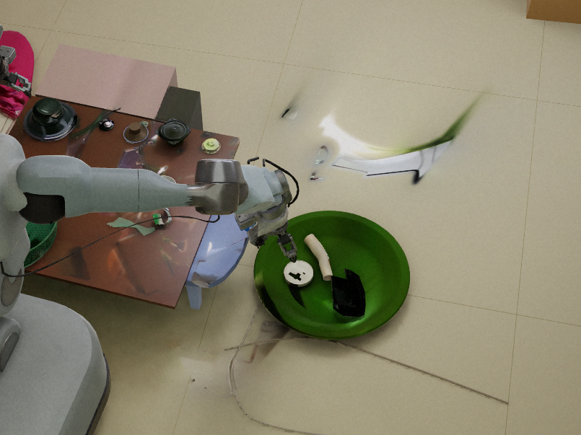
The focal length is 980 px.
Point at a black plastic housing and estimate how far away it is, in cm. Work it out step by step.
Location: (353, 286)
Opposite edges: (332, 294), (365, 291)
Span in the image = √((365 - 332)² + (294 - 291)²) = 33 px
Physical span ≈ 8.9 cm
Depth = focal length × physical span / span in the image = 980 × 8.9 / 33 = 264.3 cm
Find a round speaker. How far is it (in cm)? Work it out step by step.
Location: (40, 122)
Opposite edges: (42, 141), (57, 101)
Span in the image = √((57 - 42)² + (141 - 101)²) = 43 px
Physical span ≈ 12.3 cm
Depth = focal length × physical span / span in the image = 980 × 12.3 / 43 = 280.3 cm
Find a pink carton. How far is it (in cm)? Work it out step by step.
Location: (119, 92)
Opposite edges: (46, 69), (165, 94)
Span in the image = √((165 - 46)² + (94 - 69)²) = 122 px
Physical span ≈ 37.8 cm
Depth = focal length × physical span / span in the image = 980 × 37.8 / 122 = 303.6 cm
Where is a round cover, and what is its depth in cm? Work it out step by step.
Location: (305, 273)
Opposite edges: (283, 273), (313, 273)
Span in the image = 313 - 283 = 30 px
Physical span ≈ 8.1 cm
Depth = focal length × physical span / span in the image = 980 × 8.1 / 30 = 264.6 cm
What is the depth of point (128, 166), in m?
2.699
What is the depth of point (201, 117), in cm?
293.3
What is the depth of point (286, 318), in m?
2.562
